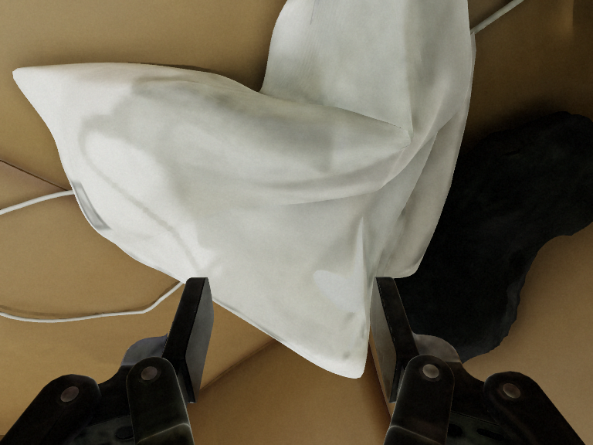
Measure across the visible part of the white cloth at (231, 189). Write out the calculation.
Physical size: about 24.3 cm
Endpoints: (72, 189), (449, 189)
Size in pixels = 449 - 72 = 377 px
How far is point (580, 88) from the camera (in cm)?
31.7
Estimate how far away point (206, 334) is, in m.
0.14
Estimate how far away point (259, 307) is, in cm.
29.5
